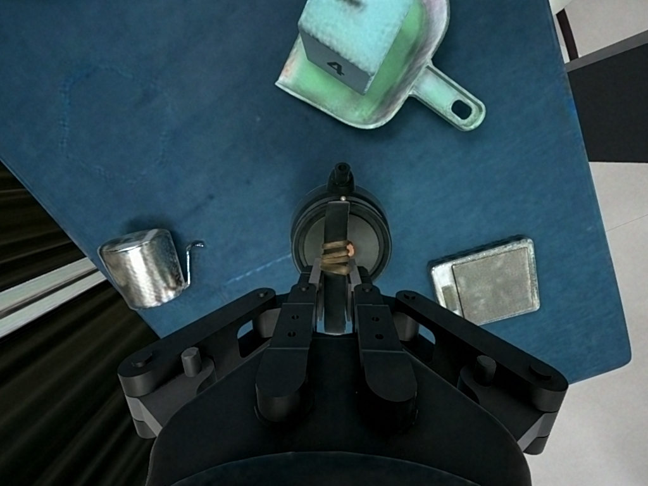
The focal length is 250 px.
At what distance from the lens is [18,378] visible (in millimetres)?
364

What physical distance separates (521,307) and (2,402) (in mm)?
703

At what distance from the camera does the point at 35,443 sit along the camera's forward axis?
0.344m

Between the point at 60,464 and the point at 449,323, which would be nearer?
the point at 449,323

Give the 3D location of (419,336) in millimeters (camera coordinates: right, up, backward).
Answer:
(43, -43, -114)

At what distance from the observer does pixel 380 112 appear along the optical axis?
10.34 inches

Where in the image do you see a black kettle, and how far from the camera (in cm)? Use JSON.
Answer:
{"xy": [317, 204], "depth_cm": 18.9}

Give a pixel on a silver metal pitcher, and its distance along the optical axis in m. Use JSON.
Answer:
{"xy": [143, 281], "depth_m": 0.278}

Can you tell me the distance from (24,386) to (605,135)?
91.0cm

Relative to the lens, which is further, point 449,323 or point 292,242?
point 292,242

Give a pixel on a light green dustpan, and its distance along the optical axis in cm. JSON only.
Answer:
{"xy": [402, 61], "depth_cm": 25.3}

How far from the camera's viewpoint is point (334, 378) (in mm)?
70

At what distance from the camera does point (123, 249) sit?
0.262 metres

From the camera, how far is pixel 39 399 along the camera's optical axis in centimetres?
37.0

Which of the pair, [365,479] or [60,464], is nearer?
[365,479]

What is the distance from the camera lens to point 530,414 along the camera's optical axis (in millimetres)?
67

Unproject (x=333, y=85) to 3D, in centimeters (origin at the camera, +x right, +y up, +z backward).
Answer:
(1.0, 16.5, -26.3)

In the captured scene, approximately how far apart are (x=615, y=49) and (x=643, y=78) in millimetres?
98

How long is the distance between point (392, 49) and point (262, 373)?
1.002 feet

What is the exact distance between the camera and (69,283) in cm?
48.7
